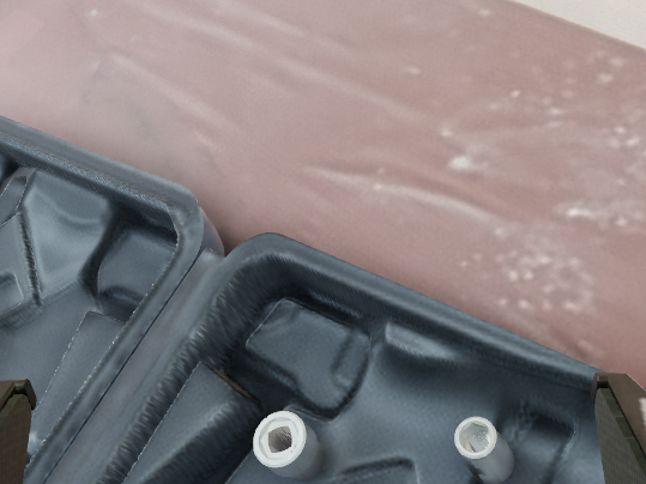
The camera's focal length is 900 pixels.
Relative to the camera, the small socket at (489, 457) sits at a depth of twenty-four centimetres.
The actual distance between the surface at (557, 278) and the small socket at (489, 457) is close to seven centimetres.
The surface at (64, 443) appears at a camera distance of twenty-eight centimetres.
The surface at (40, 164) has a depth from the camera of thirty-six centimetres.
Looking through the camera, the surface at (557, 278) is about twenty-eight centimetres away.
